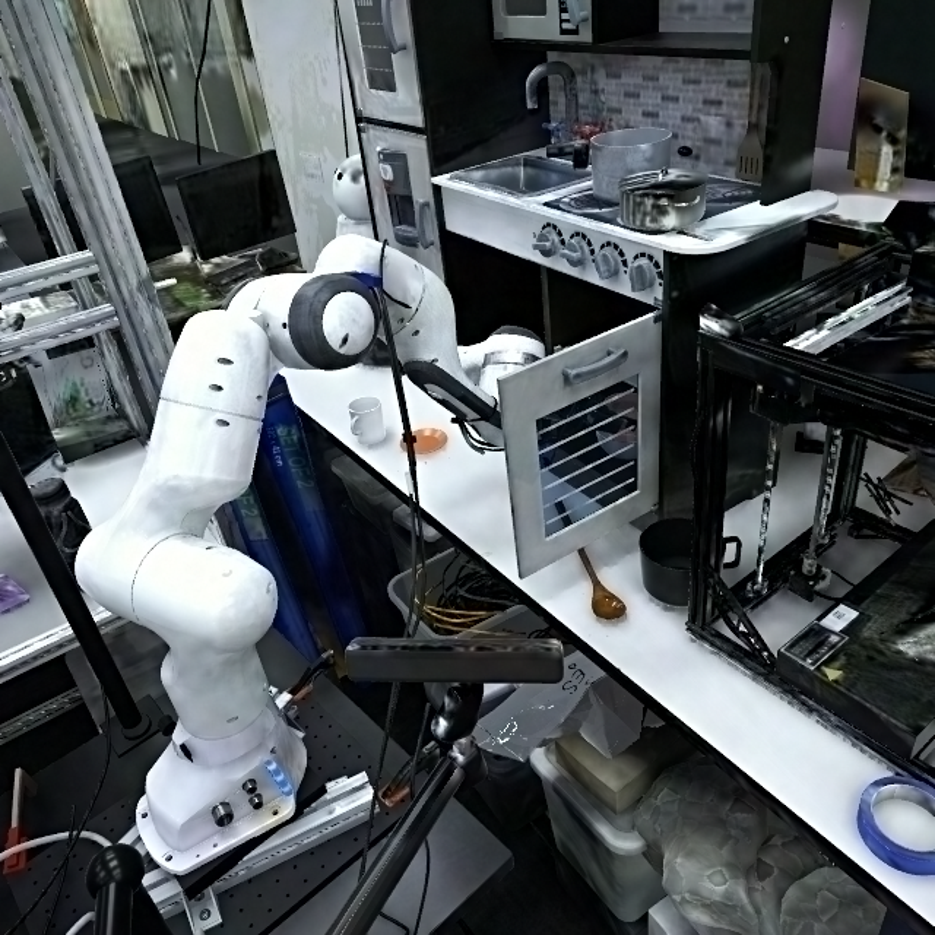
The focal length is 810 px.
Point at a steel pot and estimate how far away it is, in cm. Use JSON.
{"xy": [693, 205], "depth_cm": 106.7}
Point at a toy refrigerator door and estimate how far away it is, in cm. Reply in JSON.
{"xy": [367, 35], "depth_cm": 149.8}
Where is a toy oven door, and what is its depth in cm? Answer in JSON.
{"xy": [592, 392], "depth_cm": 111.0}
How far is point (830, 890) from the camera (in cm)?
111.2
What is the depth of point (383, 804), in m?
1.071
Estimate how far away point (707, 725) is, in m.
1.041
